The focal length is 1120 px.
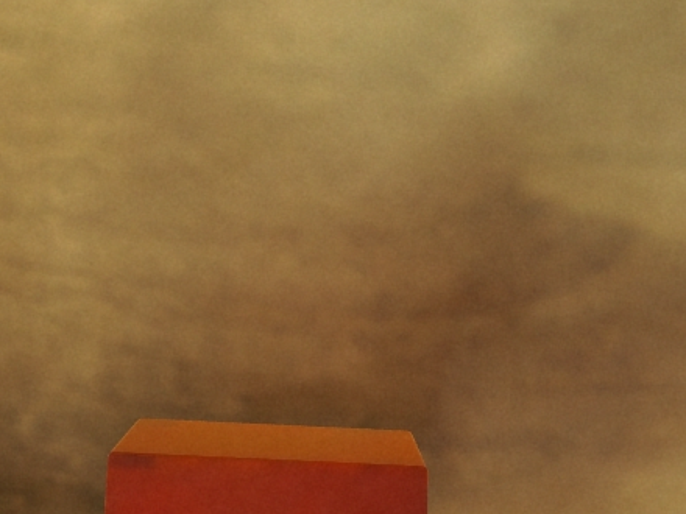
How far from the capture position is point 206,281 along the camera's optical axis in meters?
0.189

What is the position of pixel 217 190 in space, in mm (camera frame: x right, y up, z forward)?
(-21, 11, 185)

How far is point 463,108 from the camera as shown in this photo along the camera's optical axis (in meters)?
0.179

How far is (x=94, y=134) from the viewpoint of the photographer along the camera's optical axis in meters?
0.184

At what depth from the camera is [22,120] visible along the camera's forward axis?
0.604 ft

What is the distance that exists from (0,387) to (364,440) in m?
0.077

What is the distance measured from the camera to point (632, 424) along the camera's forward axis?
0.628 ft

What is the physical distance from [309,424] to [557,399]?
43mm

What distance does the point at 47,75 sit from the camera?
0.182 meters

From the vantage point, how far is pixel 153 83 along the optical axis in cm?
18.1

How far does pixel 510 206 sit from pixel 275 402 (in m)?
0.053

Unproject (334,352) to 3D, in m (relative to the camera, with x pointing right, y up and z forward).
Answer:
(-0.001, -0.016, 0.191)

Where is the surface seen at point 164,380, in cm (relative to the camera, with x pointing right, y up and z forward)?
(-3.1, -2.2, 19.5)

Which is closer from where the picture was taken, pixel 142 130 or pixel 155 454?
pixel 155 454

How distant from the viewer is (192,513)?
13.6 cm

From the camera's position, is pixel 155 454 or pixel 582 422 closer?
pixel 155 454

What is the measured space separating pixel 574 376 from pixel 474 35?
0.060 metres

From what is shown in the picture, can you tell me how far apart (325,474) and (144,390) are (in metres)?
0.067

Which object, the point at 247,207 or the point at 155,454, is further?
the point at 247,207

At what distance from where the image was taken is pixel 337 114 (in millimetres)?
180
